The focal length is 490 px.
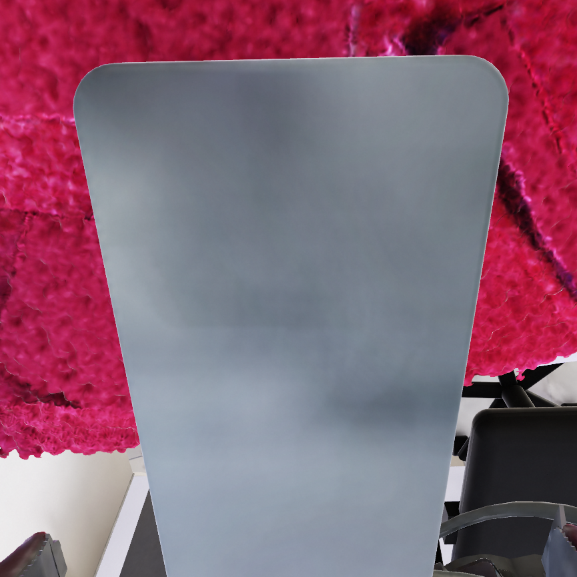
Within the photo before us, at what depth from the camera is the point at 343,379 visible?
10.3cm

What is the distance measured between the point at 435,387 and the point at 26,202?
0.132m

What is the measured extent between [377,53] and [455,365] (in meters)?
0.085

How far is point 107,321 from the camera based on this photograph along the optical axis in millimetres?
171

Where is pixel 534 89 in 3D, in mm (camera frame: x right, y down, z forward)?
(68, -55, 136)

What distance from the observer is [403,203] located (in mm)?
86

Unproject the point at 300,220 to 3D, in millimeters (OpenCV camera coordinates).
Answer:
(2, -12, 88)

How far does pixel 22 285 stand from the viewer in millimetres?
165

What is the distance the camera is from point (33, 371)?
0.588 feet

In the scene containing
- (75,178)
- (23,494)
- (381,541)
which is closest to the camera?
(381,541)

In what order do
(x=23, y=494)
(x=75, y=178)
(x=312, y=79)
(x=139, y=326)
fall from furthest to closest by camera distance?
(x=23, y=494)
(x=75, y=178)
(x=139, y=326)
(x=312, y=79)

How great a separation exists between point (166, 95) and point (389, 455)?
0.087 metres

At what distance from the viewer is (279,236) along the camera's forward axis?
0.293ft

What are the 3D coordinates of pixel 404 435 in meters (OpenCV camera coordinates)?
(0.026, 0.033, 0.109)

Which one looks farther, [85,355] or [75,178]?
[85,355]

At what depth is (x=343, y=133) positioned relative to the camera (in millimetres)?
81

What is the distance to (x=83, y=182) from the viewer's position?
148 mm

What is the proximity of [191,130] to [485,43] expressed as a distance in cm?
9.3

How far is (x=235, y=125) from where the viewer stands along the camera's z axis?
0.266 ft

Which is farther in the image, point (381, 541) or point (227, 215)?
point (381, 541)

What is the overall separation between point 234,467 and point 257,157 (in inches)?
2.81

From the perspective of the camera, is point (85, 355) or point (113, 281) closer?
point (113, 281)

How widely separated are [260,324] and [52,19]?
0.335 ft
